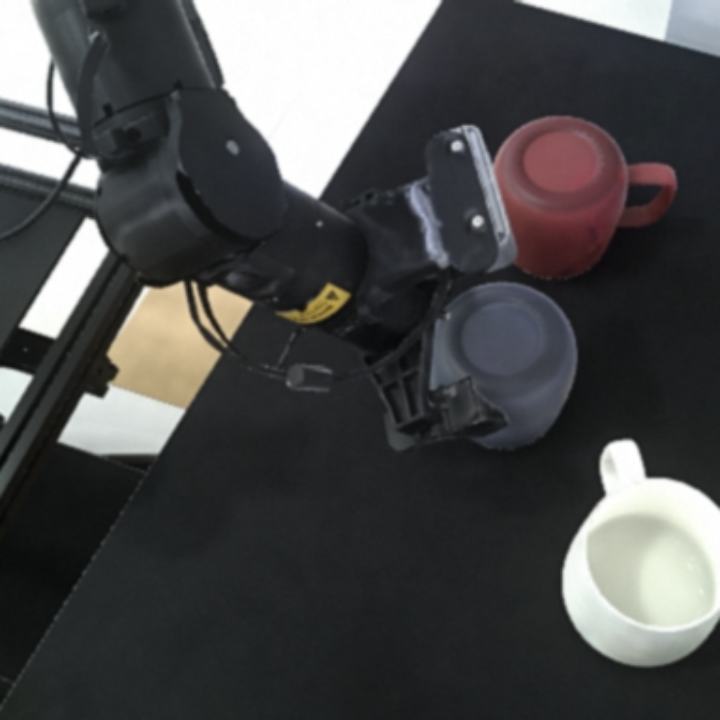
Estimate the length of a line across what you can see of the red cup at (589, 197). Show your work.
True span ≈ 9.7 cm
Edges: (572, 118), (602, 254)
Apparent span = sqrt((602 - 572)^2 + (254 - 118)^2) = 139 px
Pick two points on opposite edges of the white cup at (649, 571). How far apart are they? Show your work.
True span ≈ 11.2 cm
Edges: (618, 661), (681, 482)
Apparent span = sqrt((681 - 618)^2 + (661 - 482)^2) = 190 px
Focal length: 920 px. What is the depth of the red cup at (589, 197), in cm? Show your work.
Distance = focal length * true span / apparent span = 920 * 9.7 / 139 = 64.2 cm
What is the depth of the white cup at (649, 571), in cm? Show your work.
Distance = focal length * true span / apparent span = 920 * 11.2 / 190 = 54.2 cm
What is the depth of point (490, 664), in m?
0.554
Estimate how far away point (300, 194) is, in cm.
41.2
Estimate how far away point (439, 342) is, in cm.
55.6
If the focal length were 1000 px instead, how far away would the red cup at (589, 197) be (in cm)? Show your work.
Distance = focal length * true span / apparent span = 1000 * 9.7 / 139 = 69.8 cm
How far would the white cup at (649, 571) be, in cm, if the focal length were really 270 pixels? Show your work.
Distance = focal length * true span / apparent span = 270 * 11.2 / 190 = 15.9 cm
